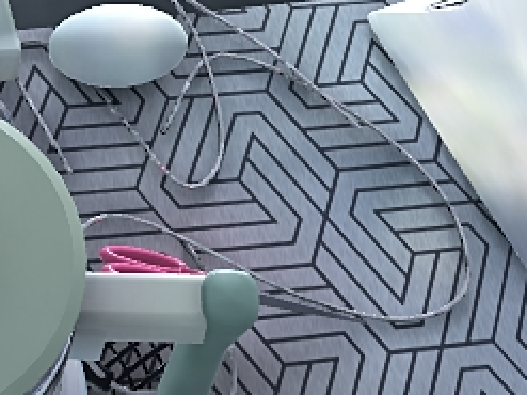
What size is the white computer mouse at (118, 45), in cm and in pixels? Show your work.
Actual size ≈ 7.7 cm
Edge pixels: (49, 45), (187, 45)
Apparent size = 187 − 49 = 138 px
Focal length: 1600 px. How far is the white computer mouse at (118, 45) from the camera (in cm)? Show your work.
Distance = focal length × actual size ÷ apparent size = 1600 × 7.7 ÷ 138 = 89.3 cm
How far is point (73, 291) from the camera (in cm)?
57.3
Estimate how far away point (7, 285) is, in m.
0.571
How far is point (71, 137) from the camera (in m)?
0.871
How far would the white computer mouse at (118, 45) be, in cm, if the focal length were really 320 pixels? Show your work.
Distance = focal length × actual size ÷ apparent size = 320 × 7.7 ÷ 138 = 17.9 cm
